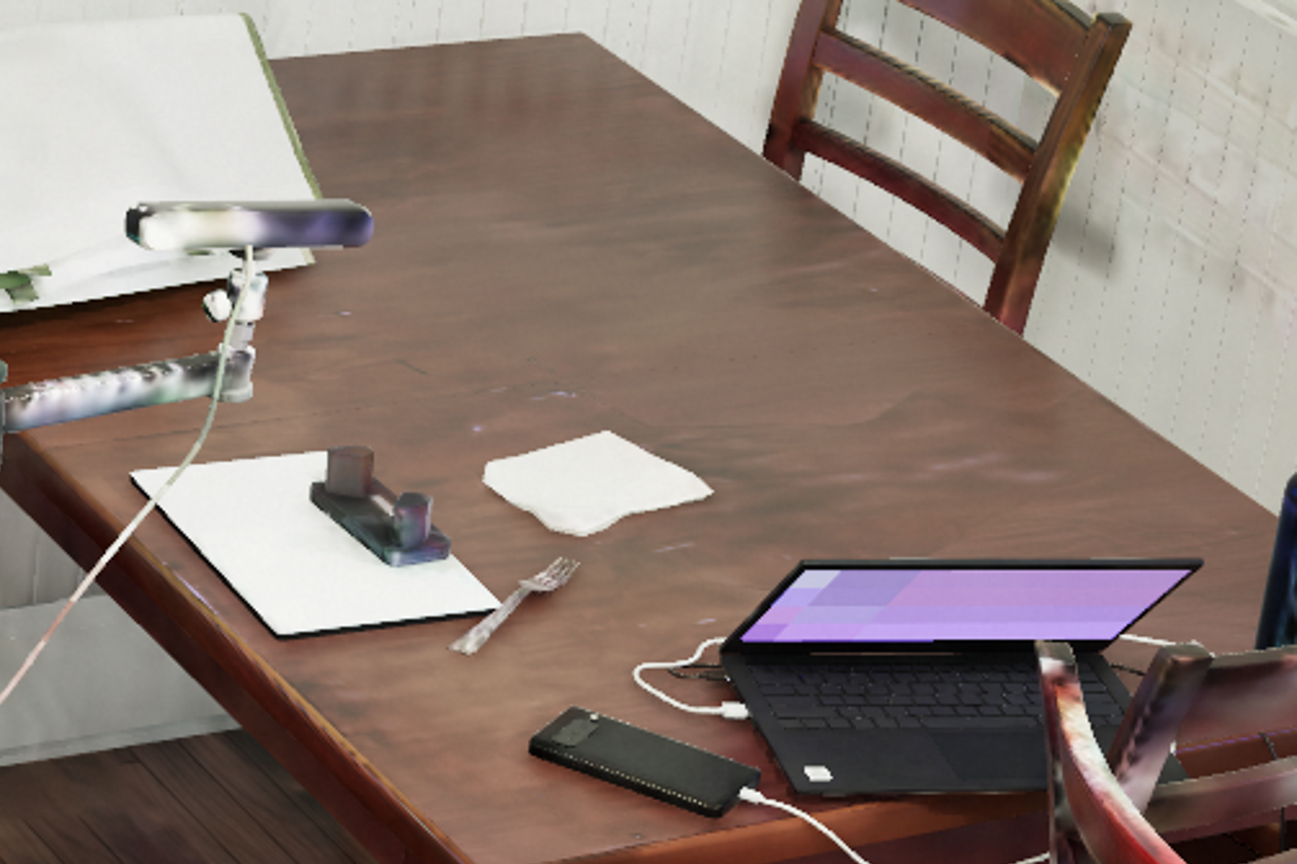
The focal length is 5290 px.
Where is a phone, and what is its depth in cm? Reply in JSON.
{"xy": [625, 746], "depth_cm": 404.5}
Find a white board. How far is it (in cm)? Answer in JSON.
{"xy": [331, 530], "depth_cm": 434.1}
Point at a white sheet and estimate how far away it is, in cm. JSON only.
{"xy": [589, 504], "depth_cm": 444.2}
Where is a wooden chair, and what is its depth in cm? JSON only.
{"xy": [1097, 847], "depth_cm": 374.3}
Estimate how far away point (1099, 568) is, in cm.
406.7
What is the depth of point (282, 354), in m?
4.663
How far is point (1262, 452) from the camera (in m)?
5.558
